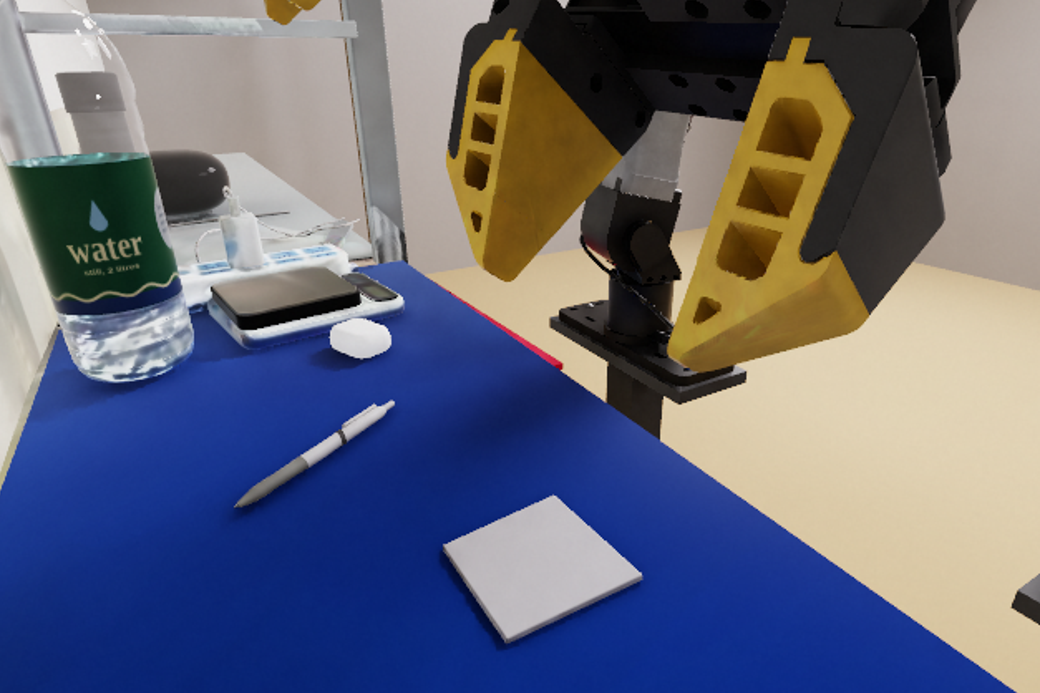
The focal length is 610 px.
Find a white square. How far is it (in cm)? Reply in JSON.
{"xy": [523, 567], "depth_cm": 32.8}
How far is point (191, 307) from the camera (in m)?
0.713
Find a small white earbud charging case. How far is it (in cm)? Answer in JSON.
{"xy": [362, 334], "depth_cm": 58.7}
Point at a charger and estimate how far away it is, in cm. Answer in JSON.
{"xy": [233, 232], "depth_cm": 72.0}
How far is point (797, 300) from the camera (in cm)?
11.6
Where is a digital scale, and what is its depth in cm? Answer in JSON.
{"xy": [289, 300], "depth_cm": 64.4}
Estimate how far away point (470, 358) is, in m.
0.587
